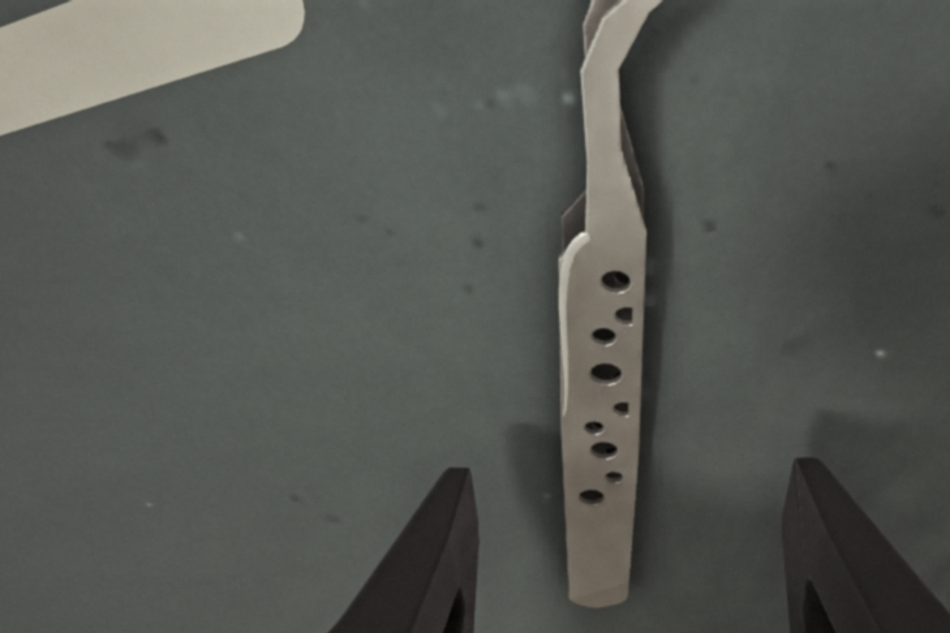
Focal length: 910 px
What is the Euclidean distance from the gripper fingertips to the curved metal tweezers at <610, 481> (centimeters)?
1.4 centimeters
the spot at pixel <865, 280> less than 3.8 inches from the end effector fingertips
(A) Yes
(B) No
(A)
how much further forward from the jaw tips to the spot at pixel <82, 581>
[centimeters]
1.7 centimeters
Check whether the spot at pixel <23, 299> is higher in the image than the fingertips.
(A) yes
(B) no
(A)
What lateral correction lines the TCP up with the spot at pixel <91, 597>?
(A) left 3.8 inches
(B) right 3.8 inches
(A)
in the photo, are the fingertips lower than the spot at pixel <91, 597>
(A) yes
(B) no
(B)
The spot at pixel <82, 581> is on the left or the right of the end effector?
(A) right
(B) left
(B)
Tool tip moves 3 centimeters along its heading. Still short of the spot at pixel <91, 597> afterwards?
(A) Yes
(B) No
(B)
